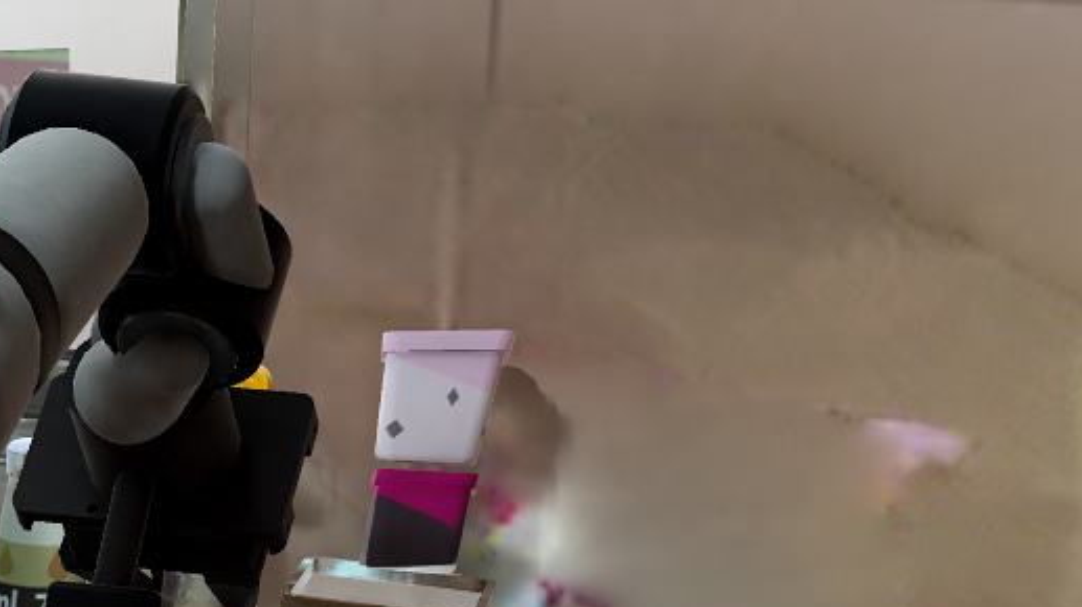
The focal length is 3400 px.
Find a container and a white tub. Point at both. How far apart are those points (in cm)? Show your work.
Container: pixel (421, 532), depth ≈ 141.6 cm
White tub: pixel (434, 392), depth ≈ 141.1 cm
Gap across the image ≈ 5.9 cm
Depth gap = 141.6 − 141.1 = 0.5 cm
Straight-line distance = √(gap across the image² + depth gap²) = √(5.9² + 0.5²) = 5.9 cm
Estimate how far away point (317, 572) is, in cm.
148.0
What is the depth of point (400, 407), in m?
1.408
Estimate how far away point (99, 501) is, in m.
1.238
